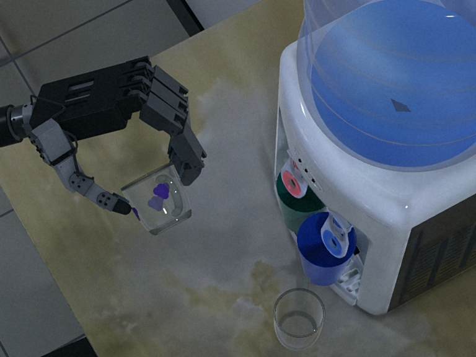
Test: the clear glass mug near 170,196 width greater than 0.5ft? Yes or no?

No

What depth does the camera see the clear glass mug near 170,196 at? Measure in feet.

6.0ft

